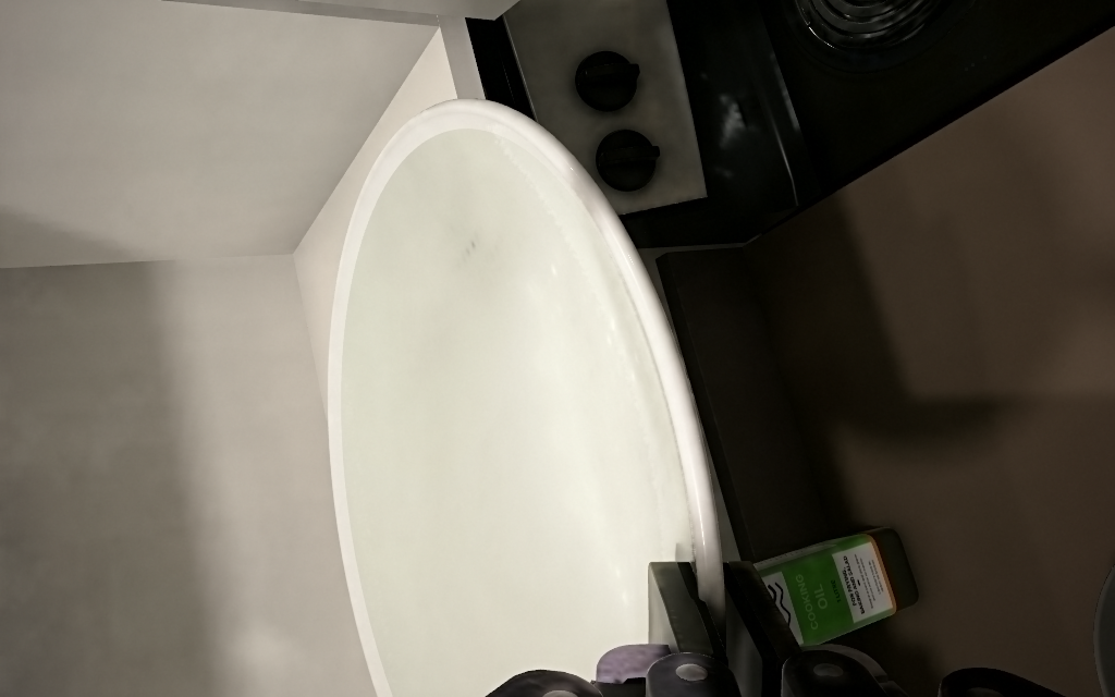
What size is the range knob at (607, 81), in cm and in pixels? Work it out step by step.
Physical size ≈ 5.3 cm
Edges: (578, 67), (633, 94)
Size in the image = √((633 − 578)² + (94 − 67)²) = 61 px
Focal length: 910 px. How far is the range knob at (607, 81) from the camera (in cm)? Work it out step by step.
Distance from the camera = focal length × physical size ÷ size in the image = 910 × 5.3 ÷ 61 = 79.1 cm
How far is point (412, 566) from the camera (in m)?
0.296
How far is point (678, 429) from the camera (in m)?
0.150
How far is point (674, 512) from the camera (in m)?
0.172
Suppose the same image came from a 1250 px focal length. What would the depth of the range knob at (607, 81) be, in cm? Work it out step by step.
Distance from the camera = focal length × physical size ÷ size in the image = 1250 × 5.3 ÷ 61 = 108.6 cm
